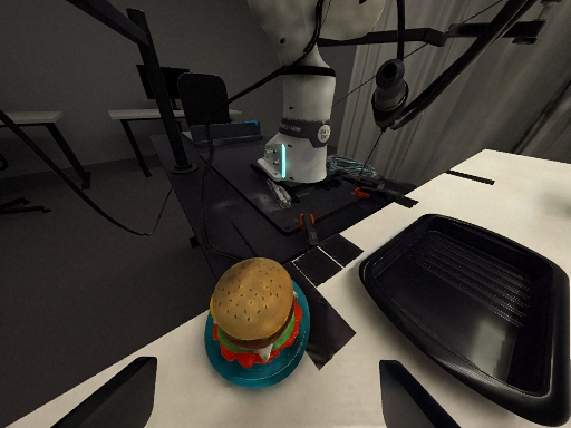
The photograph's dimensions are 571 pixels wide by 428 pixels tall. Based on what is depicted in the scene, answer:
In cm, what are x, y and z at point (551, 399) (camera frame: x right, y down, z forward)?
(17.5, 12.2, 11.6)

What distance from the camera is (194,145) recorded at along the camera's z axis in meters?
0.847

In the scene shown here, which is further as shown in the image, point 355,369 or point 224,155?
point 224,155

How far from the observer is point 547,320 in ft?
0.525

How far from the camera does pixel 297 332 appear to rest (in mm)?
148

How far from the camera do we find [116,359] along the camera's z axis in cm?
75.3

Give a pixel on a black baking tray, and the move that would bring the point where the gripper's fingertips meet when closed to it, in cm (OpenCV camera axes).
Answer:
(513,337), offset (23.2, 5.5, 9.4)

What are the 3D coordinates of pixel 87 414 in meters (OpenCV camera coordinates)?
(-0.050, 0.051, 0.045)

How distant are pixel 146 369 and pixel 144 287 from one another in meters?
1.295

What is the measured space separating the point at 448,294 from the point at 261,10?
0.489 metres

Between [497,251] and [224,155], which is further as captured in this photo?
[224,155]

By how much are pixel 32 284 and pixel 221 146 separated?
1373 mm

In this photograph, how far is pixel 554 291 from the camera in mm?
183

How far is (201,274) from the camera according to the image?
110.9cm

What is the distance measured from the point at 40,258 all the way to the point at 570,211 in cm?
241.1

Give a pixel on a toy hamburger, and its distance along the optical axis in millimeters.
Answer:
[249, 313], 120 millimeters

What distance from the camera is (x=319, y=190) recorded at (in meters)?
0.495

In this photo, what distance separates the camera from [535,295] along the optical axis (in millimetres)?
201

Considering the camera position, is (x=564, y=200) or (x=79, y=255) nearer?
(x=564, y=200)
